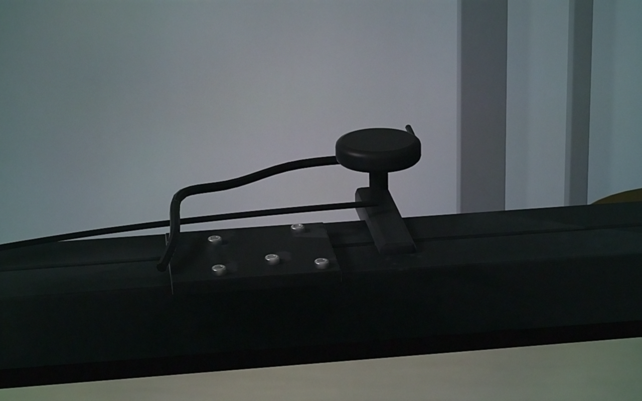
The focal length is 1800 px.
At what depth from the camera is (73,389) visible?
2.965 ft

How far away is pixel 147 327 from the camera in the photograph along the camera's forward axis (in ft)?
3.35

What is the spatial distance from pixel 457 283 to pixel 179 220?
6.55 inches

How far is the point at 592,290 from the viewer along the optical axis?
1049 millimetres

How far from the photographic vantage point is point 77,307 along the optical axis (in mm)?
1010

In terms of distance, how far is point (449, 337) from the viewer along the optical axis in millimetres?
1133

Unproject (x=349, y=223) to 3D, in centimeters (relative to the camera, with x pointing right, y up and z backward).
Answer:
(1.7, -1.4, -109.9)

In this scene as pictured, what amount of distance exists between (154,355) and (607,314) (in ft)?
0.87

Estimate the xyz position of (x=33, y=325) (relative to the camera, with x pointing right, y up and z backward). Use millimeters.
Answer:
(-161, -70, -1011)

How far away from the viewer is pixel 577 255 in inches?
41.04

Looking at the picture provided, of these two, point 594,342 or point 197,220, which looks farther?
point 197,220

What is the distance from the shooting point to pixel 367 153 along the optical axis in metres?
1.11

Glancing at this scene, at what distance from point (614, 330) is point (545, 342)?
45mm

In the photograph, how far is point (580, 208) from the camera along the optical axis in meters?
1.11

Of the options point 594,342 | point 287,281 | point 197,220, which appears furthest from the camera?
point 197,220

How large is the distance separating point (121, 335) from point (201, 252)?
0.07 meters

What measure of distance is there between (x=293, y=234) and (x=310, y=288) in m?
0.05

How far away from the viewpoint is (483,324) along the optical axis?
3.435 ft

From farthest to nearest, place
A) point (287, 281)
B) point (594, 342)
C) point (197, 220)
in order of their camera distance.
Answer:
1. point (197, 220)
2. point (287, 281)
3. point (594, 342)

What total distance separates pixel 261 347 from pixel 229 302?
34 mm

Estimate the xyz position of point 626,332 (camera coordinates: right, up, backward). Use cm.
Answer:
(19.5, -8.4, -114.8)

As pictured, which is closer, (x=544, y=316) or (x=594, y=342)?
(x=594, y=342)

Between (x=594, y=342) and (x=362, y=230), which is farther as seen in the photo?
(x=362, y=230)
